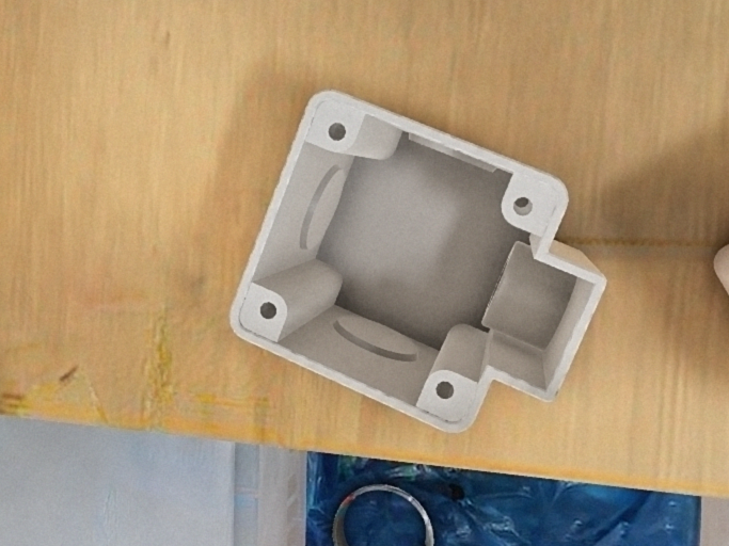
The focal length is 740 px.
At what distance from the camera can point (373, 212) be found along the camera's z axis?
0.660 ft

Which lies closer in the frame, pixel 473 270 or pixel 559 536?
pixel 473 270

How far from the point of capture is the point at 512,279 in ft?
0.555

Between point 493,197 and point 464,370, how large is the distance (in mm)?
58

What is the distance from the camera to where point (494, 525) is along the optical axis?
0.588 meters

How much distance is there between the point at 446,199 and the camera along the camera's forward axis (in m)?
0.197

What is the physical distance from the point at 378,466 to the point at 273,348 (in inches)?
18.26

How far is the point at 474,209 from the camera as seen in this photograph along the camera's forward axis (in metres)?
0.196

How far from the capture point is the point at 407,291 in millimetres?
202

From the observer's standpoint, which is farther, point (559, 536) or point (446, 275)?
point (559, 536)

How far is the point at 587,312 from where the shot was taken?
143 mm

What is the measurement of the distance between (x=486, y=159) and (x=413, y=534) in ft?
1.689

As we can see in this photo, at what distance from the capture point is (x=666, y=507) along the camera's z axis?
54.9 centimetres

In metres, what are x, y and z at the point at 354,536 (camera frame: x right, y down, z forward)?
(-0.008, 0.213, 0.611)

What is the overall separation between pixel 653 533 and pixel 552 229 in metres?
0.490

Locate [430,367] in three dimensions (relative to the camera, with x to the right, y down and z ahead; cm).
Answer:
(1.6, 2.3, 18.4)

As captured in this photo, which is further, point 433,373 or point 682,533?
point 682,533

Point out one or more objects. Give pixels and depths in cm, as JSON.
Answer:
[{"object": "white junction box", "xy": [402, 215], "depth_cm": 20.0}]
